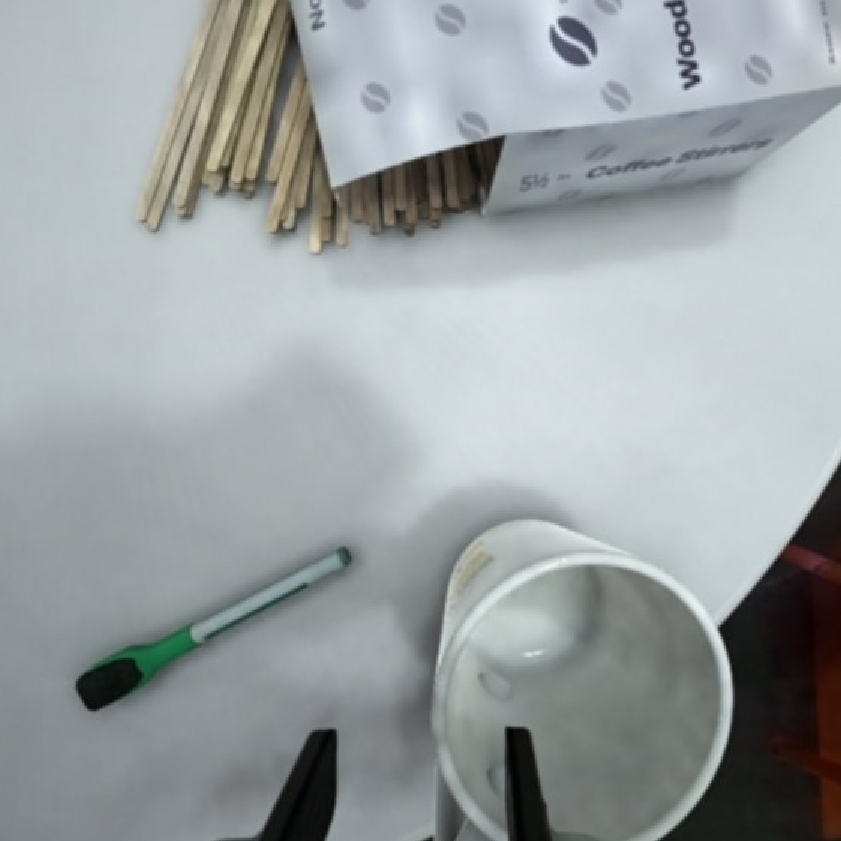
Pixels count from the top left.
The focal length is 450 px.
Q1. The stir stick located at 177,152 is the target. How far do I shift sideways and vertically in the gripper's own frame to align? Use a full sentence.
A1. Move the gripper 12.1 cm to the left and 20.7 cm up.

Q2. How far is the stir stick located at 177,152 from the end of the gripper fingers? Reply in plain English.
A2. Straight-line range from the fingertips to the stir stick located at 177,152: 25.7 cm.

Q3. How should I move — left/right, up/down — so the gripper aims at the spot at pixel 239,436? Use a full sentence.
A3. The alignment correction needed for the spot at pixel 239,436 in the end effector's frame is 9.6 cm to the left and 7.6 cm up.

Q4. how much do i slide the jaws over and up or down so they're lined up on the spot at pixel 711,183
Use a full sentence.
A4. The alignment correction needed for the spot at pixel 711,183 in the end effector's frame is 13.8 cm to the right and 20.7 cm up.

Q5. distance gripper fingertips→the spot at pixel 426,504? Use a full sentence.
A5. The Euclidean distance from the gripper fingertips to the spot at pixel 426,504 is 11.4 cm.

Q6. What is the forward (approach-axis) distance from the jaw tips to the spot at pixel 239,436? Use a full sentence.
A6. The fingertips would draw even with the spot at pixel 239,436 after a forward move of 9.6 cm.

